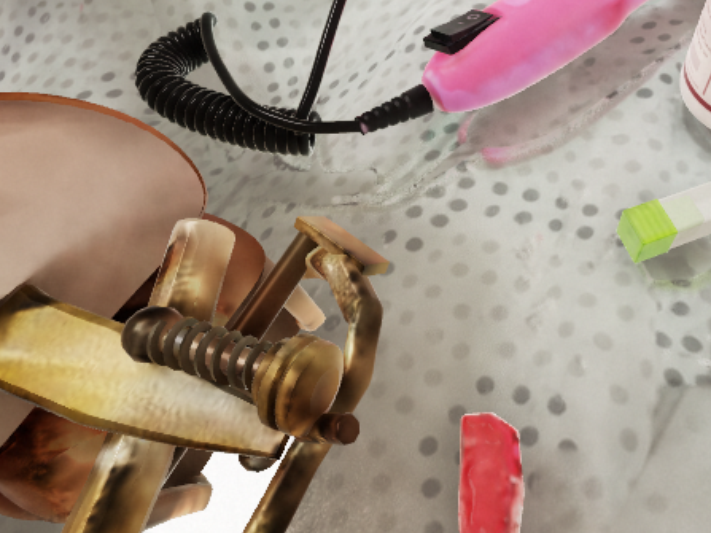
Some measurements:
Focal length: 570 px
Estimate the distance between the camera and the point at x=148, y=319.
approximately 80 millimetres

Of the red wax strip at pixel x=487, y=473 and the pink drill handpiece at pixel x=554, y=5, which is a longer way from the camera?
the pink drill handpiece

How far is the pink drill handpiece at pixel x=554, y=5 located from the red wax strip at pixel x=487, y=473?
approximately 132 millimetres

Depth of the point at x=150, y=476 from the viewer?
approximately 82 millimetres

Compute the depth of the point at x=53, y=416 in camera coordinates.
approximately 132 millimetres

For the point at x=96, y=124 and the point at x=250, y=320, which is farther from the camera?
the point at x=96, y=124

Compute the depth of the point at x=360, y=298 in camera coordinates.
approximately 83 millimetres

